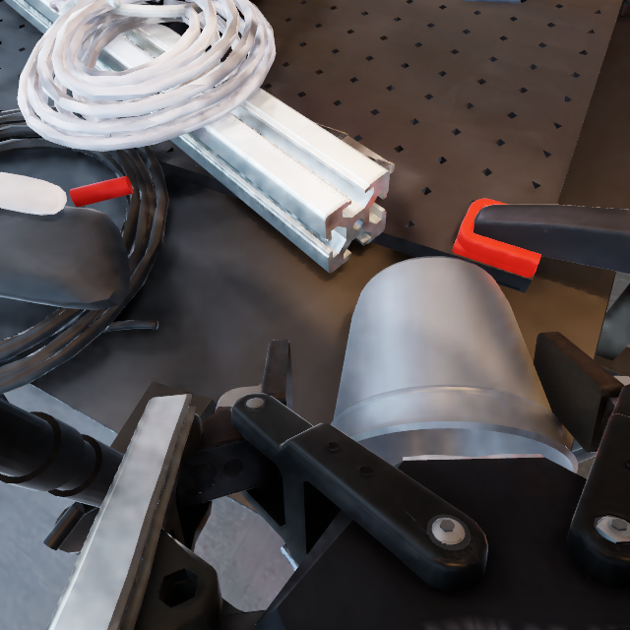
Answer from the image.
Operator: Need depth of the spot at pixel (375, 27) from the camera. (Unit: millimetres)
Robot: 328
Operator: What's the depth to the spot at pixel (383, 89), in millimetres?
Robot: 292
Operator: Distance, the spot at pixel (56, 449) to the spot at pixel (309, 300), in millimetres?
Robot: 129
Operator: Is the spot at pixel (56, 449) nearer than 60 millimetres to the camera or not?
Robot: no
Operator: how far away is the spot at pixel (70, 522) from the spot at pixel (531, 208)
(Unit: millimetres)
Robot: 225
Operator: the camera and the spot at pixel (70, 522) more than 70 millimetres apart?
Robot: yes
